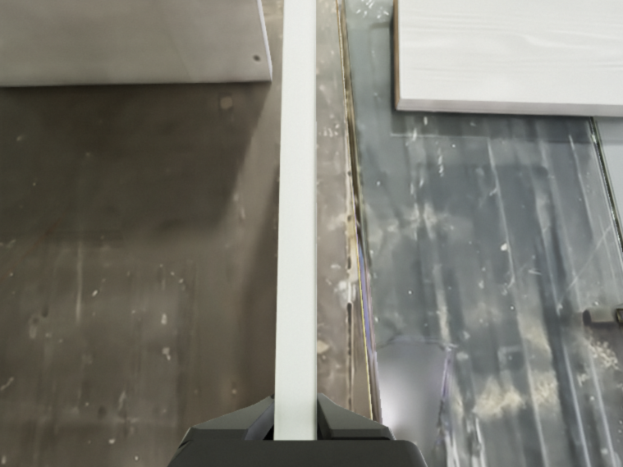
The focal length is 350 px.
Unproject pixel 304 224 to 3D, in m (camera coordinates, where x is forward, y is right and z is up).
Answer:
(0.172, -0.003, 0.004)

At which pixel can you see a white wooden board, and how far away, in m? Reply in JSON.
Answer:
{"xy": [300, 74], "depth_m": 0.192}

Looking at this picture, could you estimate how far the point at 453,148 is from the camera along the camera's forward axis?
1.114ft

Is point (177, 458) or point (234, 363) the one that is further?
point (234, 363)

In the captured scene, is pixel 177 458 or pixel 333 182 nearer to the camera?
pixel 177 458

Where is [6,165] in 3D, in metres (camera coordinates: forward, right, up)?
(0.337, -0.294, 0.066)

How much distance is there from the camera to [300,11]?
0.20 m

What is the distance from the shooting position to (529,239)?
1.050ft

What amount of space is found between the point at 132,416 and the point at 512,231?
1.210 ft

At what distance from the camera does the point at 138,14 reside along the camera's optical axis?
274 mm

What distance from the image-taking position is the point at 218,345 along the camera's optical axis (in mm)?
299

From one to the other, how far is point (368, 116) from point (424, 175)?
3.18 inches

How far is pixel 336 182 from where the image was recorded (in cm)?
33.1

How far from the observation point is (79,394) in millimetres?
291

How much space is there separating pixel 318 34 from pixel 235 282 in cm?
27.0

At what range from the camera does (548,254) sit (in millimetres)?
317

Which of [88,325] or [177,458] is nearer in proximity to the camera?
[177,458]

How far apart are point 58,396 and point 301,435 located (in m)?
0.26
